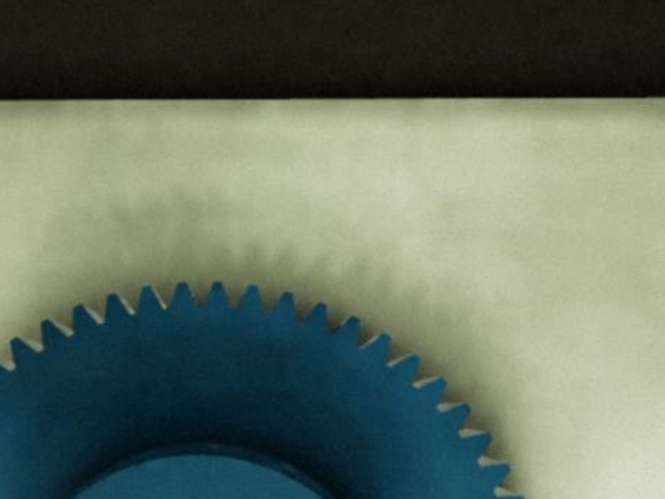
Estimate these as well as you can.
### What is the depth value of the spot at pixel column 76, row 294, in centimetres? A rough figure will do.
11 cm

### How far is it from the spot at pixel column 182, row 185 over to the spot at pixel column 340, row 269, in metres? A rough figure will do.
0.02 m

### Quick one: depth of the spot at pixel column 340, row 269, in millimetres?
111 mm

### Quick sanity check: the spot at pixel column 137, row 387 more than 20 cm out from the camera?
no

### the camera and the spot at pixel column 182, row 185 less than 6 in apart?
yes

